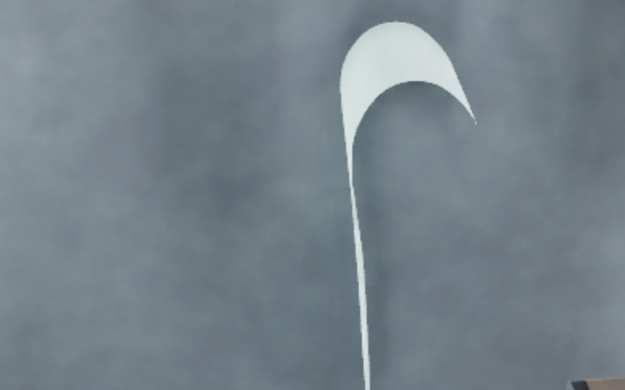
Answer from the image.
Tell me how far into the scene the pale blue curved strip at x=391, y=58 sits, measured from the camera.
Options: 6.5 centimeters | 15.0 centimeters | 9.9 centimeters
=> 15.0 centimeters
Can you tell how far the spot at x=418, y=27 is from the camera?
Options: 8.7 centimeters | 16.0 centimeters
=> 16.0 centimeters
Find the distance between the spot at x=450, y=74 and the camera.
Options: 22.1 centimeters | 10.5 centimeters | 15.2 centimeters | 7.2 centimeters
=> 15.2 centimeters
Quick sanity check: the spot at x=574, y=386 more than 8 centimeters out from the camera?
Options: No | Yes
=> Yes
